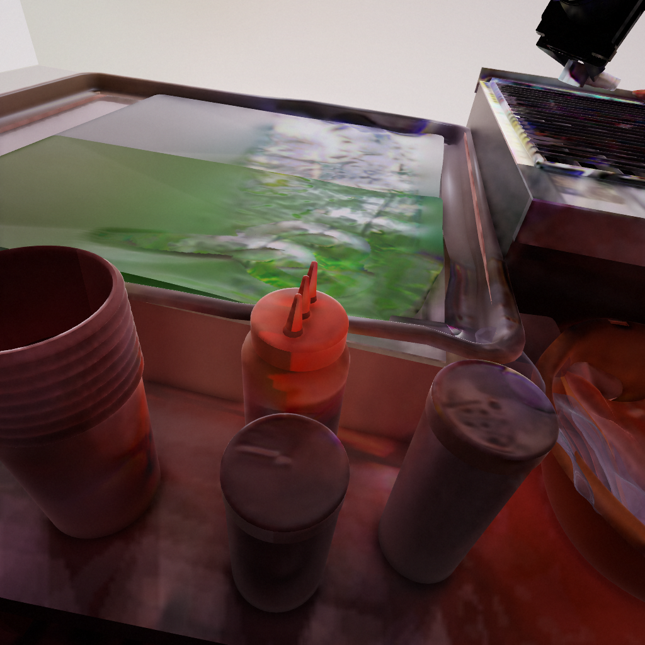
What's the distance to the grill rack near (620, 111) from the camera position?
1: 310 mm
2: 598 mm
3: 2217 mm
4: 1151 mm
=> 2
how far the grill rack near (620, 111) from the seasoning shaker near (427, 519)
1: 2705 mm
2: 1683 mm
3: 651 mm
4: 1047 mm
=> 3
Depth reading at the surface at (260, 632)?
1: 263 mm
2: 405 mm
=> 1
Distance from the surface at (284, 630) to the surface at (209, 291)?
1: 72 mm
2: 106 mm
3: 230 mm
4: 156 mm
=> 3
